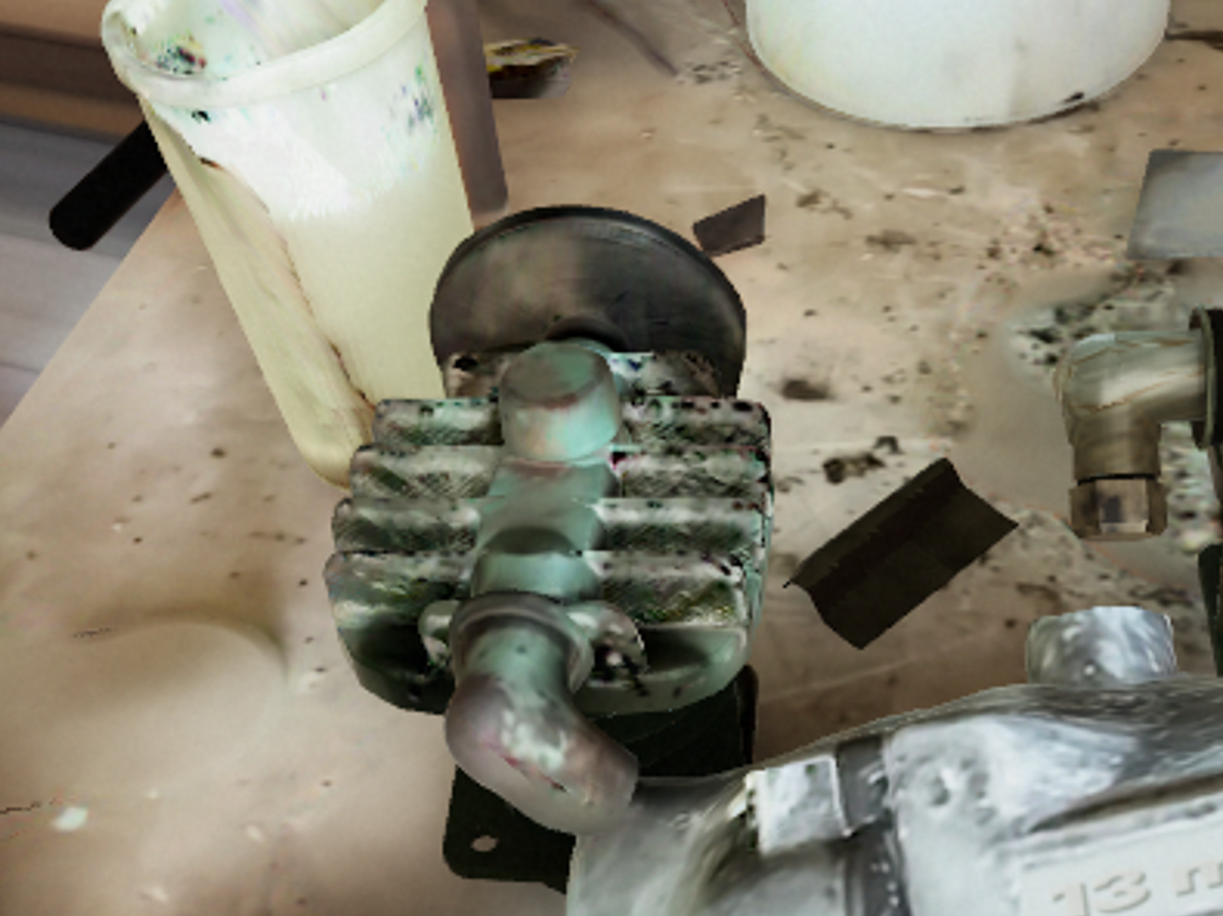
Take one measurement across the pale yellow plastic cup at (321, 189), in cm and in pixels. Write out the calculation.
Actual size ≈ 8.1 cm
Endpoints: (207, 245), (448, 129)
Apparent size = √((448 - 207)² + (245 - 129)²) = 267 px
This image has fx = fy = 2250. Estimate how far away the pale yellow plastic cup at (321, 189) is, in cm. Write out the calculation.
Depth = focal length × actual size / apparent size = 2250 × 8.1 / 267 = 68.3 cm
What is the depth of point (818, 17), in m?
0.871
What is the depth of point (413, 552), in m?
0.530
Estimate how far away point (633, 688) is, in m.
0.529
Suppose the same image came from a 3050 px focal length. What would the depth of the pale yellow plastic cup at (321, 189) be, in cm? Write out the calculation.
Depth = focal length × actual size / apparent size = 3050 × 8.1 / 267 = 92.5 cm
